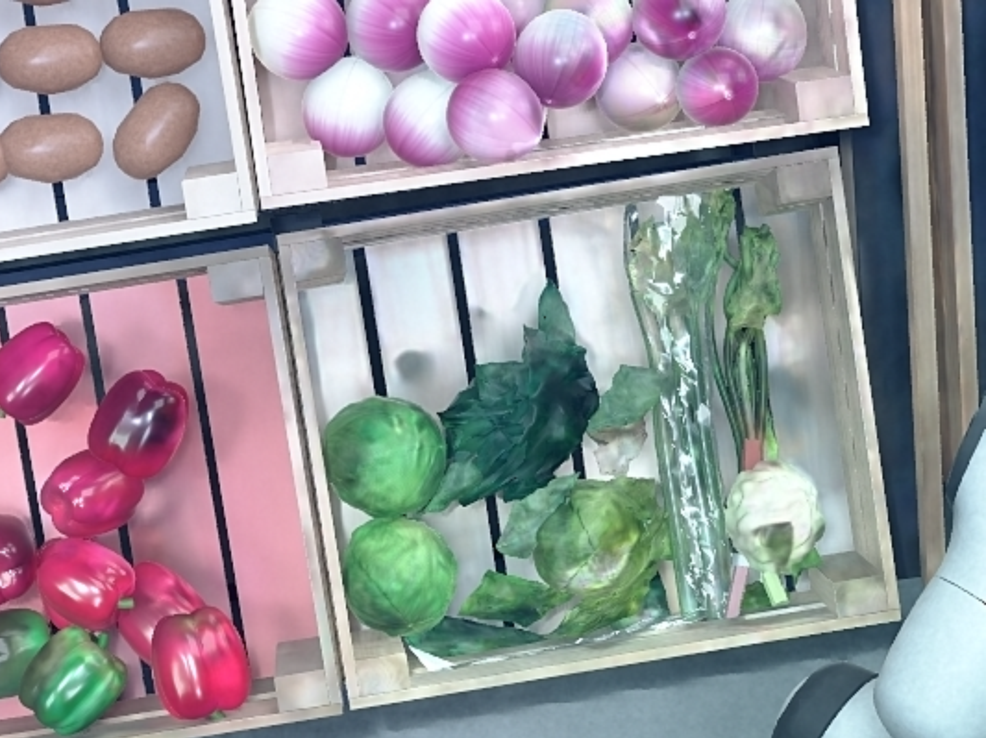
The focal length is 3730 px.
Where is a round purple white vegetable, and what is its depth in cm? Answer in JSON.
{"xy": [566, 52], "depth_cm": 262.3}
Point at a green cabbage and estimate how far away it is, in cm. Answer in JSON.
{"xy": [402, 454], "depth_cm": 287.0}
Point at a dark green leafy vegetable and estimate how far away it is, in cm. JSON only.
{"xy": [491, 426], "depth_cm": 289.7}
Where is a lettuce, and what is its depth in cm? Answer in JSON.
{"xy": [557, 520], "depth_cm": 287.2}
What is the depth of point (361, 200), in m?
3.513
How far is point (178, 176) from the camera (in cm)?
275.9
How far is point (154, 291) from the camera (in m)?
2.938
